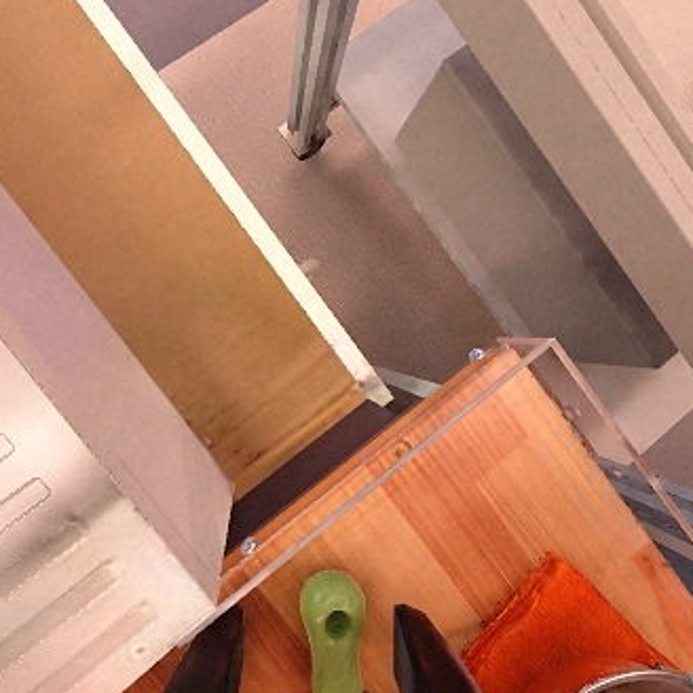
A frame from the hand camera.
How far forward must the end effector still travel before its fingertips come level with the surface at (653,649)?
2.3 cm
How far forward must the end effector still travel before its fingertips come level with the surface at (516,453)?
2.0 cm
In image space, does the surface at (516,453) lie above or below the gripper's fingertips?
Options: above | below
above
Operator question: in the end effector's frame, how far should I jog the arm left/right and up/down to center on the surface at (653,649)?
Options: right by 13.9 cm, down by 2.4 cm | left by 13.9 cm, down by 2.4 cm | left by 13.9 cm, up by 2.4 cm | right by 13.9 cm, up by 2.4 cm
right by 13.9 cm, down by 2.4 cm
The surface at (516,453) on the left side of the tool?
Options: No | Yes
No
